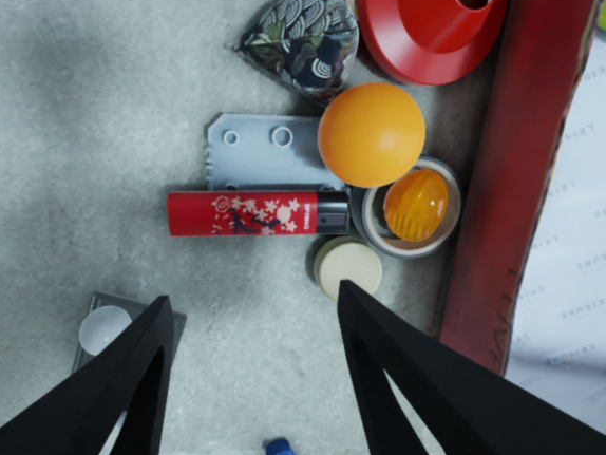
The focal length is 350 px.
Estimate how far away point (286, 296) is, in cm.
18.5
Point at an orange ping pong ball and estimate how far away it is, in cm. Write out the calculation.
Pixel: (354, 125)
Edge pixels: (318, 135), (425, 135)
Size in pixels = 425 - 318 = 107 px
True size: about 3.9 cm
Distance from the camera = focal length * true size / size in pixels = 350 * 3.9 / 107 = 12.8 cm
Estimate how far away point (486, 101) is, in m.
0.17
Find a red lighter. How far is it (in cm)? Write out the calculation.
Pixel: (290, 220)
Edge pixels: (167, 214), (349, 212)
Size in pixels = sqrt((349 - 167)^2 + (214 - 212)^2) = 182 px
True size: about 8.0 cm
Distance from the camera = focal length * true size / size in pixels = 350 * 8.0 / 182 = 15.4 cm
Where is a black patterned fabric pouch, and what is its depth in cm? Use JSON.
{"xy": [324, 27], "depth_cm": 12.2}
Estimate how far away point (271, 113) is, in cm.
16.5
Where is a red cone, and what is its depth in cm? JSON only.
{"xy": [425, 31], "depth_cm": 14.1}
